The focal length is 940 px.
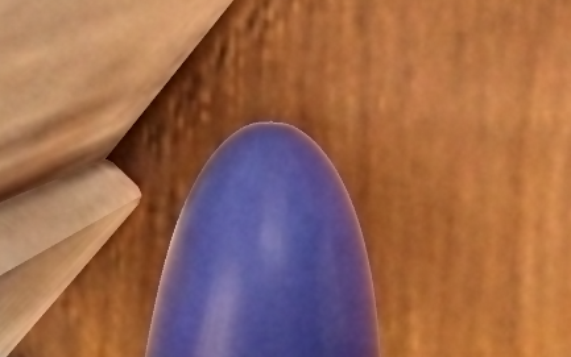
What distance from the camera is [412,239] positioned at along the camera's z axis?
0.181 metres

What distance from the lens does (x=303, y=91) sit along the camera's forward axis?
0.180 meters

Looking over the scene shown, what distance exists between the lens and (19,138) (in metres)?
0.139

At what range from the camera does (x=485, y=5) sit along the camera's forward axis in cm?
16.7

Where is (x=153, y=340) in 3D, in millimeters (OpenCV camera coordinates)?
(-20, 24, 140)

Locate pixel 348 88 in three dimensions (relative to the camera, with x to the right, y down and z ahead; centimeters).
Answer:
(1.2, -1.7, 17.8)

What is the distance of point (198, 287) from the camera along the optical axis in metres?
0.133

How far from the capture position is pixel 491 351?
18.2 cm

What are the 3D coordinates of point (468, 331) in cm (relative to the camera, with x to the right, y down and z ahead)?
(3.6, 3.0, 18.3)

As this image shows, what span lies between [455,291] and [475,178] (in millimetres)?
23

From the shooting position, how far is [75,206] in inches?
6.73

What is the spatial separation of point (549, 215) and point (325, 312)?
0.200ft

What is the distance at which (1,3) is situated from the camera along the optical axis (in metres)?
0.100

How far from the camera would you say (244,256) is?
5.13 inches
